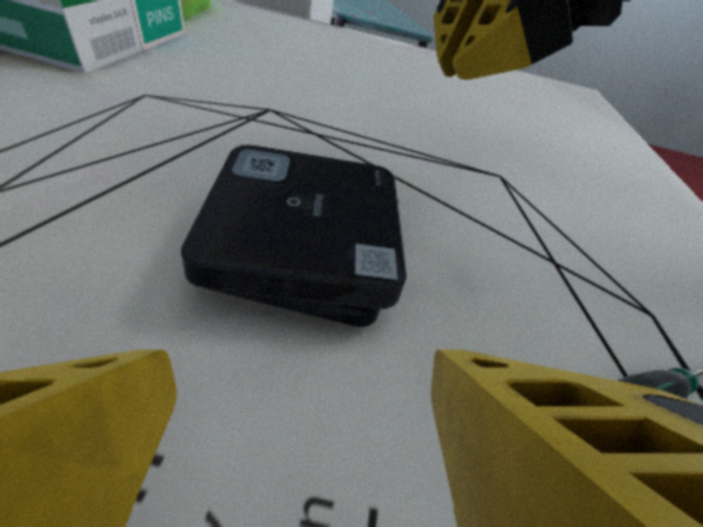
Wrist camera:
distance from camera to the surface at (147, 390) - 2.7 inches
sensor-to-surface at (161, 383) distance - 2.9 inches
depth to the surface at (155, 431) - 2.8 inches
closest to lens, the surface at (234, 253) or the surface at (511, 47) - The surface at (234, 253)
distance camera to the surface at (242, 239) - 6.8 inches
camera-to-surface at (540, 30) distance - 7.7 inches
